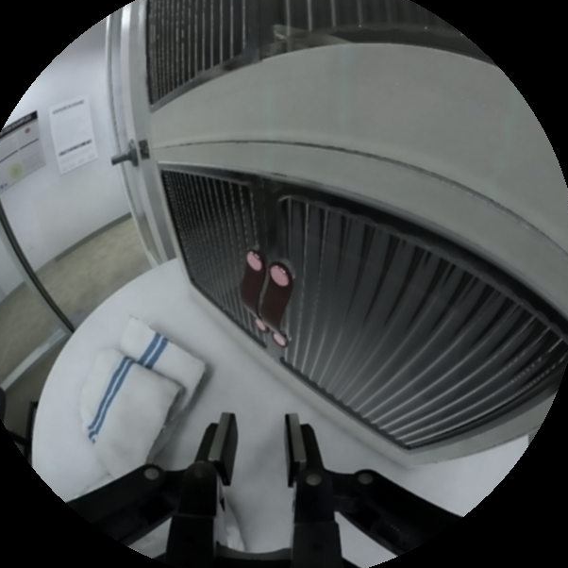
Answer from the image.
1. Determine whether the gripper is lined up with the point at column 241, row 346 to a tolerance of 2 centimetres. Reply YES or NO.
NO
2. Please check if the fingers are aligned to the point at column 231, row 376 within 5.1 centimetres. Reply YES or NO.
NO
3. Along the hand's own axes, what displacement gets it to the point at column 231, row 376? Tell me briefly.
Shift 5 centimetres left, 7 centimetres down and 17 centimetres forward.
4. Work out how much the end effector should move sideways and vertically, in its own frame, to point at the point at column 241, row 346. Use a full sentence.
It's 4 centimetres left and 3 centimetres down in the gripper's frame.
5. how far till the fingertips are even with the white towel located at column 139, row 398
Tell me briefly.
9 centimetres along the approach axis.
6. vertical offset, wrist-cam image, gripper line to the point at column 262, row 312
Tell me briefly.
Shift 5 centimetres up to line up.
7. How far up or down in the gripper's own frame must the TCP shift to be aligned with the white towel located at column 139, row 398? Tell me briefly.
Shift 7 centimetres down.
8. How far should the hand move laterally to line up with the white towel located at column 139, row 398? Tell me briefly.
It comes to 16 centimetres left.
